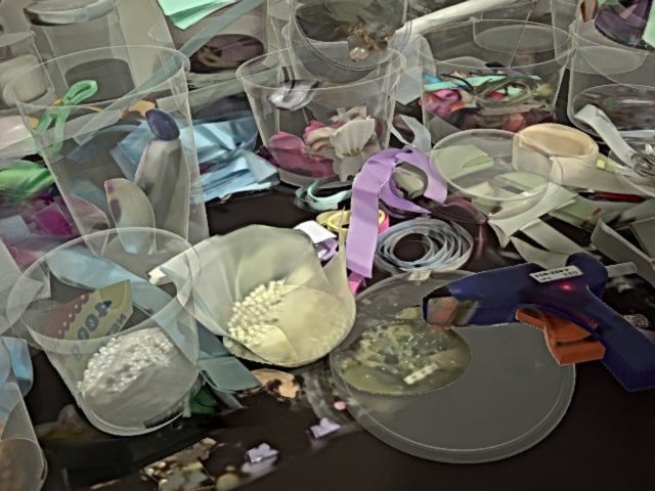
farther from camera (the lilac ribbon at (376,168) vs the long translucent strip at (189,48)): the lilac ribbon
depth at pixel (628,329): 31.0 centimetres
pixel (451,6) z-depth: 61.9 centimetres
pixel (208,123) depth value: 51.8 centimetres
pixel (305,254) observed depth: 37.4 centimetres
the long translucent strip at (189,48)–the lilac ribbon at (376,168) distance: 17.7 centimetres
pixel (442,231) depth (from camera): 43.4 centimetres
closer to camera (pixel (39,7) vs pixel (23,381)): pixel (23,381)
